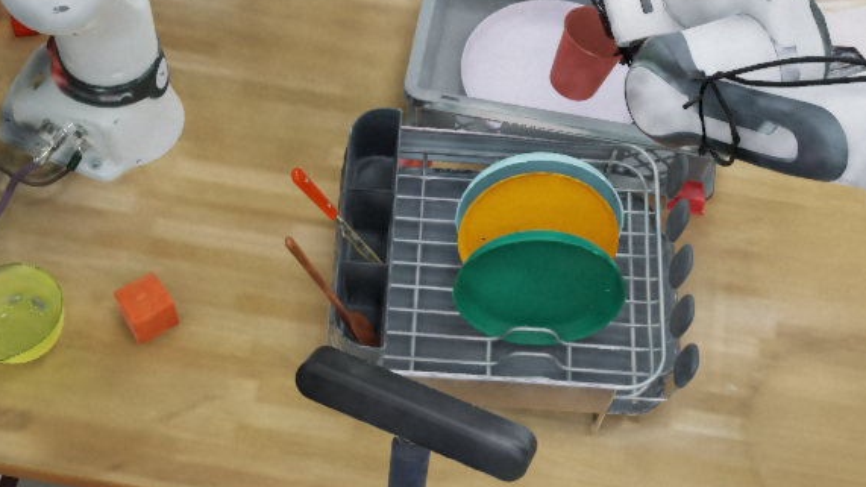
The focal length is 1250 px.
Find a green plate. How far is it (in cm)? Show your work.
Position in the image: (499, 289)
Opposite edges: (455, 278), (626, 291)
Span in the image = √((626 - 455)² + (291 - 278)²) = 171 px
Physical span ≈ 18.4 cm
Depth = focal length × physical span / span in the image = 1250 × 18.4 / 171 = 134.5 cm
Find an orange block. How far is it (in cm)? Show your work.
Position in the image: (146, 320)
Opposite edges: (132, 280), (161, 333)
Span in the image = √((161 - 132)² + (333 - 280)²) = 60 px
Physical span ≈ 7.0 cm
Depth = focal length × physical span / span in the image = 1250 × 7.0 / 60 = 145.8 cm
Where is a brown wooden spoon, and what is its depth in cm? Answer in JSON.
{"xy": [360, 323], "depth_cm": 136.0}
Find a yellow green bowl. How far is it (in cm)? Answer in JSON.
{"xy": [3, 316], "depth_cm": 143.2}
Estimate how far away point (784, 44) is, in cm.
106.7
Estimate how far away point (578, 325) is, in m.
1.397
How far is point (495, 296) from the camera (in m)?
1.371
